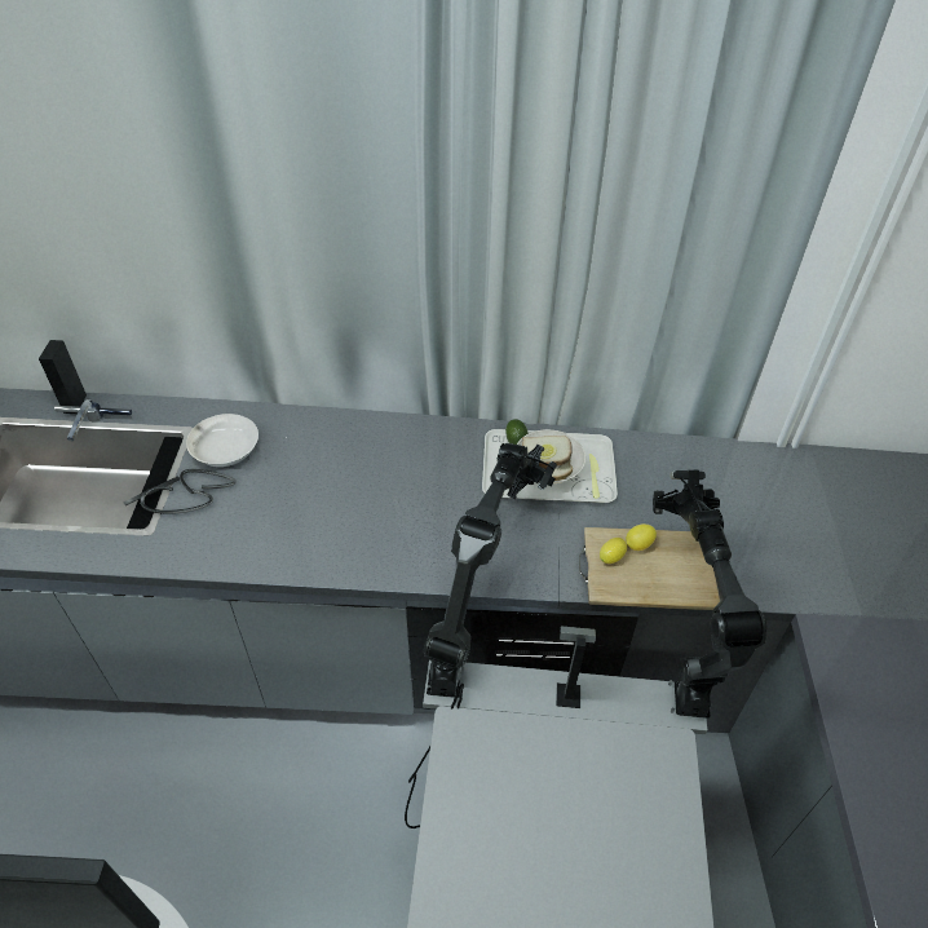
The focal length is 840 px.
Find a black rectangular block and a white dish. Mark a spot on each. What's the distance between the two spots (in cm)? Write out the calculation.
Black rectangular block: at (69, 385), depth ≈ 243.9 cm
White dish: at (232, 446), depth ≈ 241.8 cm
Difference in the image plane ≈ 50.8 cm
Depth difference = 243.9 - 241.8 = 2.1 cm
Straight-line distance = √(difference in the image plane² + depth difference²) = √(50.8² + 2.1²) = 50.8 cm
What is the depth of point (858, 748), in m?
1.86
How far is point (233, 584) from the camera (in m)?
2.12
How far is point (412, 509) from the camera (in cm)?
228.4
